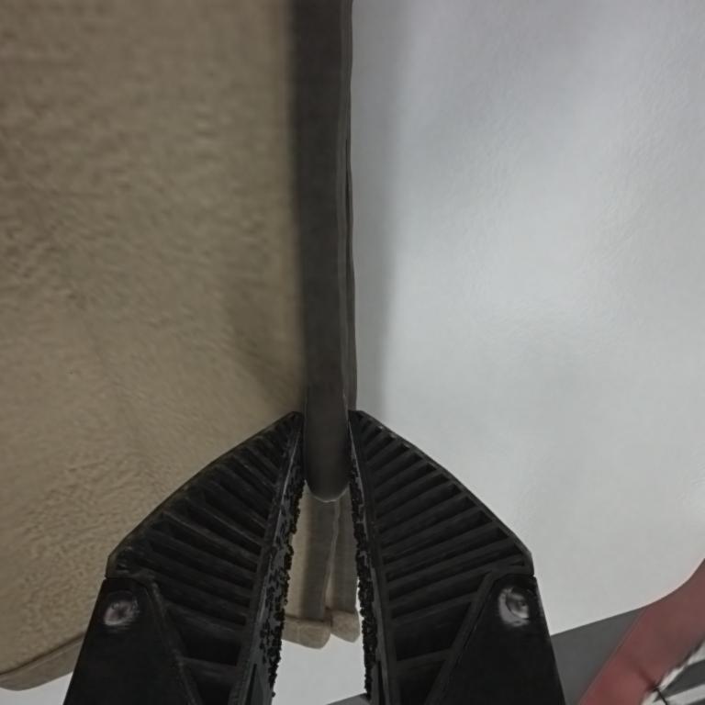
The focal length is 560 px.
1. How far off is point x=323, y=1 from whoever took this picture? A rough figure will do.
9 cm
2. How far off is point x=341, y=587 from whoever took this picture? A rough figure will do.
23 cm
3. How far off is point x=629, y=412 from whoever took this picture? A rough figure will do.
26 cm
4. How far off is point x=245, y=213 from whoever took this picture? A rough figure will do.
12 cm
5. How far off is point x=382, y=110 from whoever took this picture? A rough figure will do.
14 cm
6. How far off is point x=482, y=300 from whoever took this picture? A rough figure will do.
20 cm
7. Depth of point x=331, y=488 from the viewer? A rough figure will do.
12 cm
